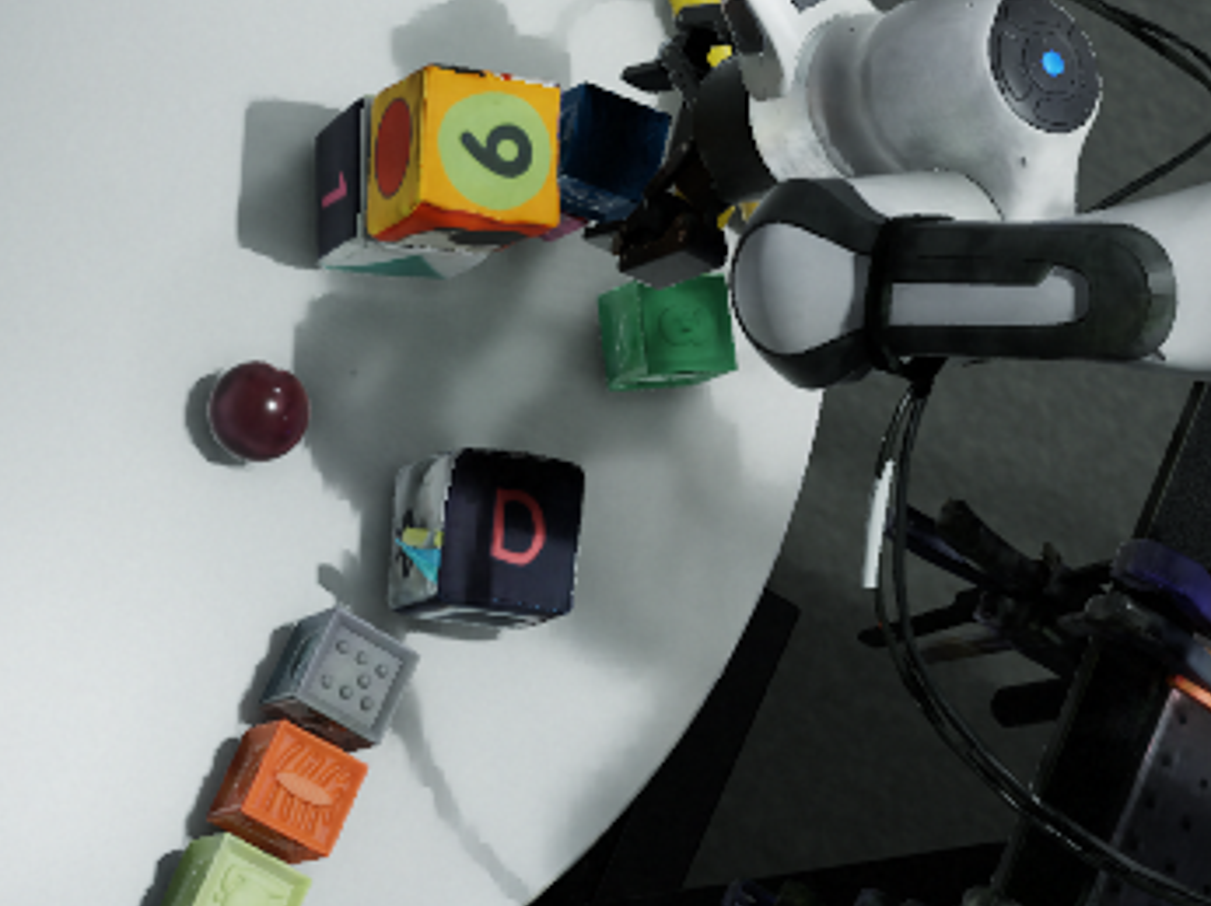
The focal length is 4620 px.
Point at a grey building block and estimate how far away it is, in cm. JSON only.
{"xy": [323, 694], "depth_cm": 238.3}
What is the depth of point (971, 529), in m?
2.510
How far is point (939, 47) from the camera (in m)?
2.190
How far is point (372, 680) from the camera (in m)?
2.396
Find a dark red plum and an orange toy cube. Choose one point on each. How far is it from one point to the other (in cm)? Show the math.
Dark red plum: at (257, 421), depth ≈ 240.4 cm
Orange toy cube: at (456, 194), depth ≈ 235.0 cm
Difference in the image plane ≈ 15.8 cm
Depth difference = 240.4 - 235.0 = 5.4 cm
Total distance = sqrt(difference in the image plane^2 + depth difference^2) = sqrt(15.8^2 + 5.4^2) = 16.7 cm
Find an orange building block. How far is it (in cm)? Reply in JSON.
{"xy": [288, 767], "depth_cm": 236.6}
